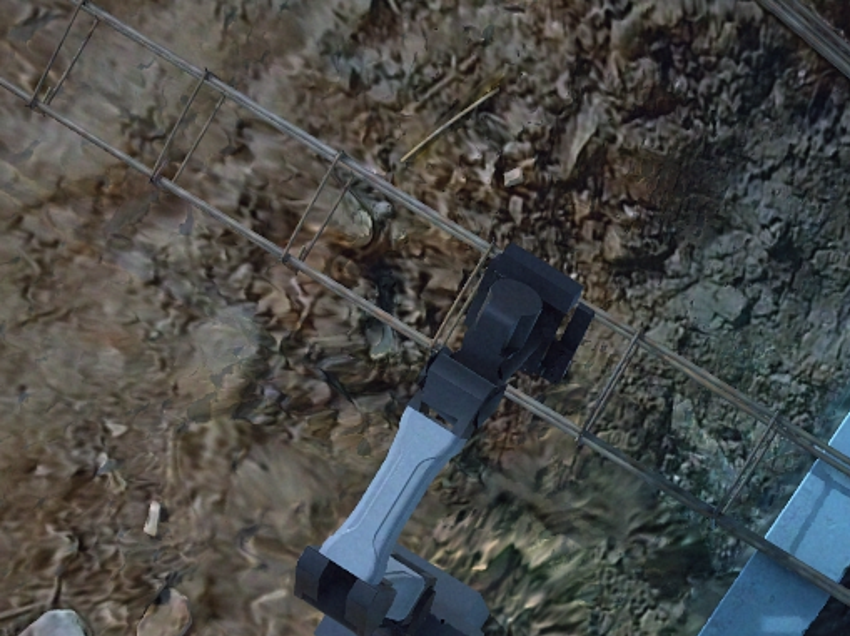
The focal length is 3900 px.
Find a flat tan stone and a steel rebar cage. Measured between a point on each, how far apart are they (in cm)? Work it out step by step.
Flat tan stone: pixel (172, 608), depth ≈ 467.3 cm
Steel rebar cage: pixel (700, 506), depth ≈ 435.0 cm
Gap across the image ≈ 63.2 cm
Depth gap = 467.3 − 435.0 = 32.3 cm
Straight-line distance = √(gap across the image² + depth gap²) = √(63.2² + 32.3²) = 71.0 cm
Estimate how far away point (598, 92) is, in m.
4.728
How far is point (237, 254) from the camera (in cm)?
475.3
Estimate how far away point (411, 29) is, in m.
4.786
